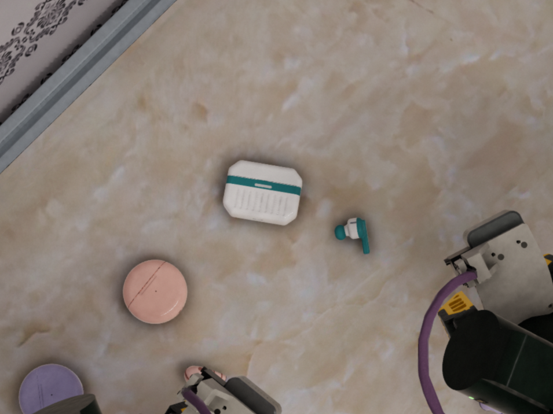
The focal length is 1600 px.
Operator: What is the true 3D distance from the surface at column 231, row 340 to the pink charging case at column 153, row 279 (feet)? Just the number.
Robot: 0.3
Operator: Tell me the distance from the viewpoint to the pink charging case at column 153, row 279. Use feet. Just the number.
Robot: 4.2
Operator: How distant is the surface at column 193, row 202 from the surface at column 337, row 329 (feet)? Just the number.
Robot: 0.5
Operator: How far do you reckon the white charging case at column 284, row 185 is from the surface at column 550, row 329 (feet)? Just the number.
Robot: 0.9
